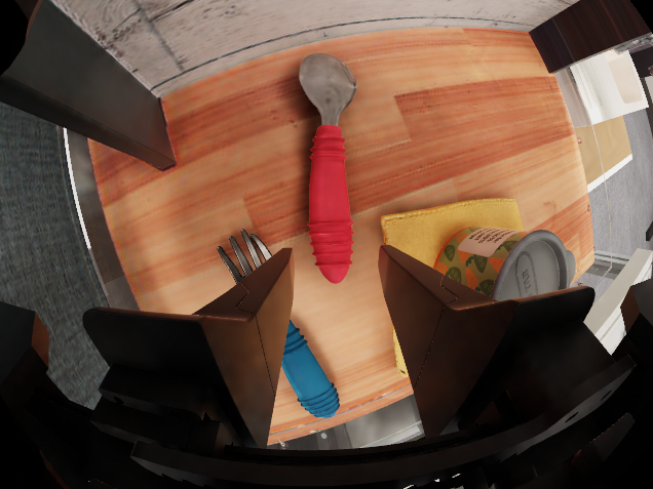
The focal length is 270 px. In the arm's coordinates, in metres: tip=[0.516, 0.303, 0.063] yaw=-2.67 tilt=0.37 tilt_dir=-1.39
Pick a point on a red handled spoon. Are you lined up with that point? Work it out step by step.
Red handled spoon: pixel (336, 223)
Where the gripper would land: (326, 249)
Error right in the picture ≈ 0.006 m
Error up in the picture ≈ 0.012 m
Picture right, in the arm's axes = (cos(yaw), sin(yaw)) = (cos(-2.67), sin(-2.67)) = (-0.891, -0.454)
Picture up, in the arm's axes = (-sin(yaw), cos(yaw)) = (0.454, -0.891)
Move = error right × picture right + error up × picture up = 0.006 × (-0.891, -0.454) + 0.012 × (0.454, -0.891) = (0.000, -0.013) m
New position = tip + move = (0.516, 0.303) + (0.000, -0.013) = (0.516, 0.290) m
Distance to move = √(0.000² + (-0.013)²) = 0.013 m
Lined up (within 0.02 m)? 0.013 < 0.02, so yes
